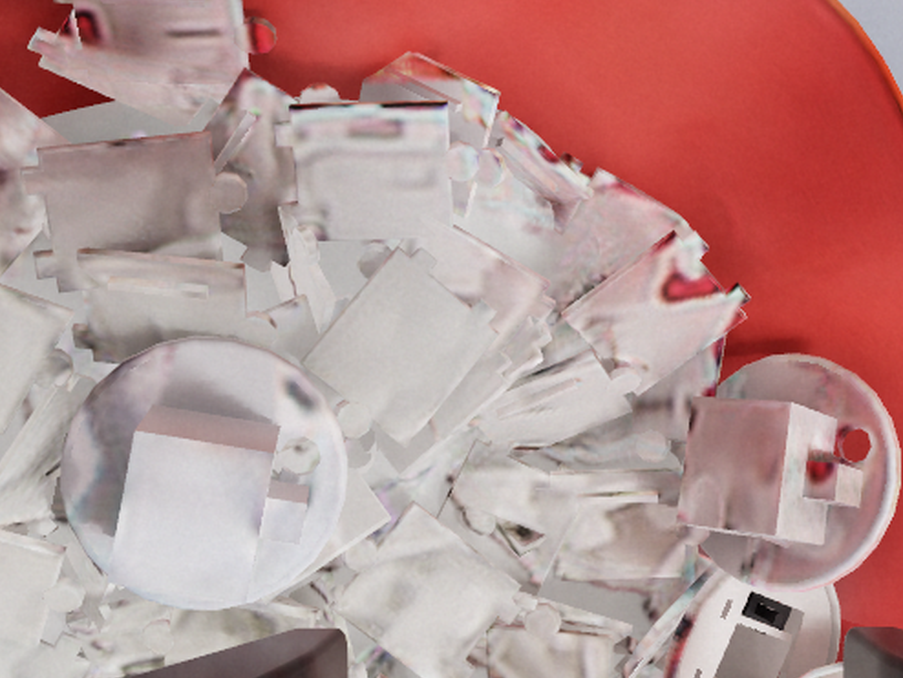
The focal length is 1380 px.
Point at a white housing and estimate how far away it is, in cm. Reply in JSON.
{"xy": [808, 503], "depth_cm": 18.0}
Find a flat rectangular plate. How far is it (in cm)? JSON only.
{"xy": [121, 212], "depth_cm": 15.5}
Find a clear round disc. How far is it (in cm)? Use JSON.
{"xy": [132, 490], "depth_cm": 14.7}
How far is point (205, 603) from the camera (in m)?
0.164
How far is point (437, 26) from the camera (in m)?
0.163
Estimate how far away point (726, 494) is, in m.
0.178
